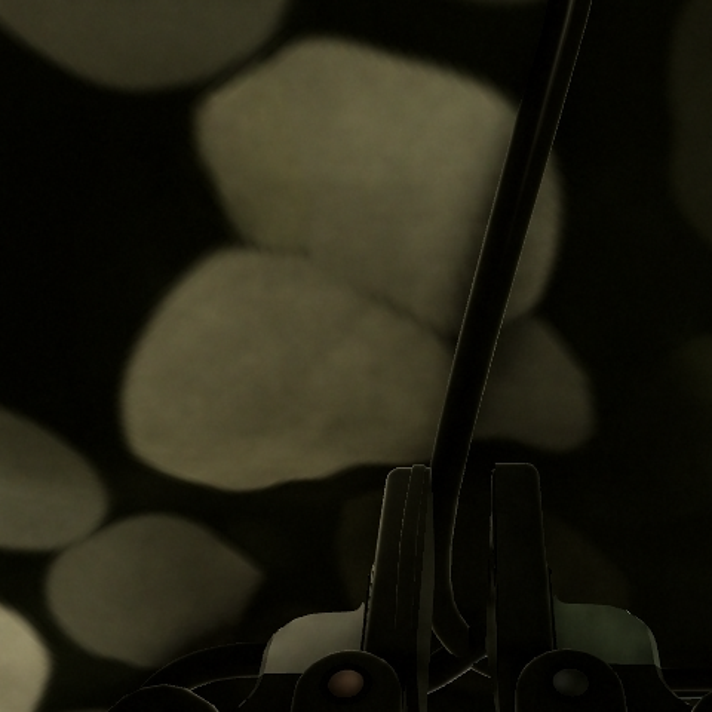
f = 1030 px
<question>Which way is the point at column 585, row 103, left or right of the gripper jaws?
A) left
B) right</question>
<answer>B)</answer>
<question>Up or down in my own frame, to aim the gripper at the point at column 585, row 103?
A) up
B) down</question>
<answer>A)</answer>
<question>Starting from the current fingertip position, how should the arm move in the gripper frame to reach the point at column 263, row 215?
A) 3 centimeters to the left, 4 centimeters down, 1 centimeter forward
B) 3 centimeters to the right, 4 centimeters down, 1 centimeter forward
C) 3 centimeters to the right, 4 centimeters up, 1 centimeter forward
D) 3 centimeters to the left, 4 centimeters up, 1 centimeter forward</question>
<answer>D)</answer>
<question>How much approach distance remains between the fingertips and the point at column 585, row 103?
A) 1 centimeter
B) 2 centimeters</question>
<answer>A)</answer>
